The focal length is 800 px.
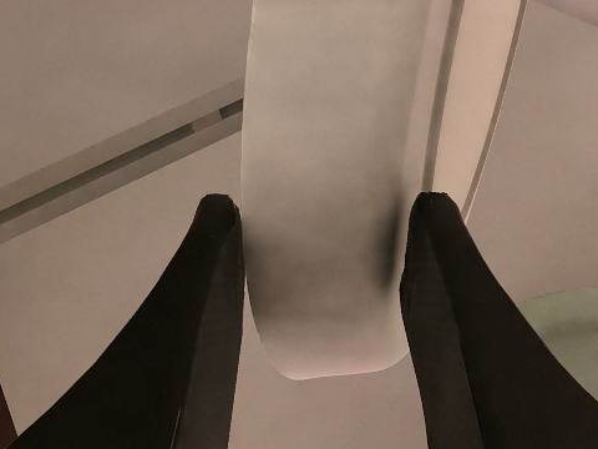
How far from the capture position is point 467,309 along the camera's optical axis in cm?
10.2

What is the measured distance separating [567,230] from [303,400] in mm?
223

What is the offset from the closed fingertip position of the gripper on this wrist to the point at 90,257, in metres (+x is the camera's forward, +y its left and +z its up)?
(0.511, 0.170, -0.022)

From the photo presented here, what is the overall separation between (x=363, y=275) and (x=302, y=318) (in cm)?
1.6

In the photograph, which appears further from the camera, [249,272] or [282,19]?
[249,272]

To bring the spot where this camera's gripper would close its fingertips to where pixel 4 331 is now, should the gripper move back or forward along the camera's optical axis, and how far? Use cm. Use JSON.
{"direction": "forward", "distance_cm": 46.5}

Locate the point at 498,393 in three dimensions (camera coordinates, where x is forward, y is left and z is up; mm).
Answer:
(88, -22, -19)

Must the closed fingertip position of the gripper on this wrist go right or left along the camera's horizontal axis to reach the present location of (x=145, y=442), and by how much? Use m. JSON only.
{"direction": "left", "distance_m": 0.020}

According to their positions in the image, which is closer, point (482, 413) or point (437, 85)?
point (482, 413)

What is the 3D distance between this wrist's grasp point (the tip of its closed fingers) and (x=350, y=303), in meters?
0.011

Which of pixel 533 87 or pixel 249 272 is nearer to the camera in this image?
pixel 249 272

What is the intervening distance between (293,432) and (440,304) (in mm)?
386

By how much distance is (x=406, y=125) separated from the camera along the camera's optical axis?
0.388 feet

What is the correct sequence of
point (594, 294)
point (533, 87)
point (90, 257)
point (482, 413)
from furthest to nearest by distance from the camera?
point (533, 87), point (90, 257), point (594, 294), point (482, 413)

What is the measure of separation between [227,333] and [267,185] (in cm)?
2.3

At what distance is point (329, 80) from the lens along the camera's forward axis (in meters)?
0.111

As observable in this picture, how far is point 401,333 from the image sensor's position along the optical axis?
0.168m

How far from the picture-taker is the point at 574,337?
0.455m

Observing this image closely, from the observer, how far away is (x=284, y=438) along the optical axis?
0.477 m

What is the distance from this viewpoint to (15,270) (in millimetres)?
653

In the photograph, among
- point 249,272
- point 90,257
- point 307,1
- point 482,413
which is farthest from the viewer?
point 90,257

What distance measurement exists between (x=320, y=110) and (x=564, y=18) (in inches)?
29.06

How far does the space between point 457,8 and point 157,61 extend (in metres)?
0.780

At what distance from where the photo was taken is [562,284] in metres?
0.522

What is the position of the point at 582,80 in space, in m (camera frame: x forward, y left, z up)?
(0.694, -0.247, 0.126)

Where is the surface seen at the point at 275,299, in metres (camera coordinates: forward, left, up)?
(0.136, 0.004, -0.013)

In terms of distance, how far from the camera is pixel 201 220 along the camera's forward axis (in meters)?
0.121
